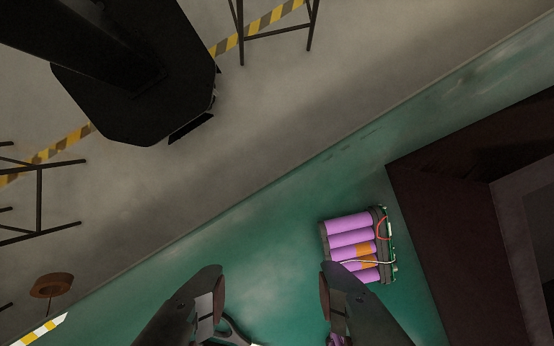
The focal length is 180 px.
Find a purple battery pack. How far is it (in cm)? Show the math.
Location: (345, 246)
Edge pixels: (322, 255), (392, 242)
Apparent span = √((392 - 322)² + (255 - 242)²) = 71 px
Real span ≈ 9.3 cm
Distance from the camera = focal length × real span / apparent span = 180 × 9.3 / 71 = 23.6 cm
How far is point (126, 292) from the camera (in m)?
0.25
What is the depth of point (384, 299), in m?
0.27
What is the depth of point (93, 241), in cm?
100.4
